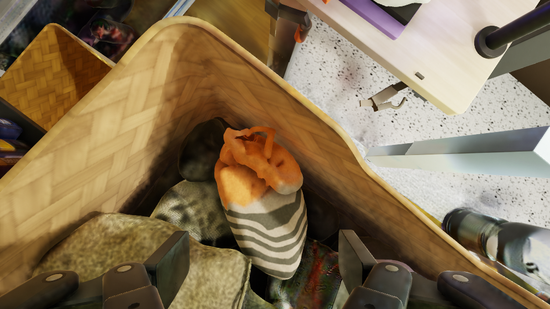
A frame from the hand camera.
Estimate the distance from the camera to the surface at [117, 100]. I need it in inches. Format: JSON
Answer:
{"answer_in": 4.6}
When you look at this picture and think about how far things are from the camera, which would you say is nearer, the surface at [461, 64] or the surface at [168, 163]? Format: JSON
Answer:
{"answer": "surface at [168, 163]"}
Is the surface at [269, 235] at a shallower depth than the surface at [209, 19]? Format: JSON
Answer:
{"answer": true}
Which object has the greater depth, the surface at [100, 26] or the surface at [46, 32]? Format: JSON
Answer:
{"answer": "surface at [100, 26]"}
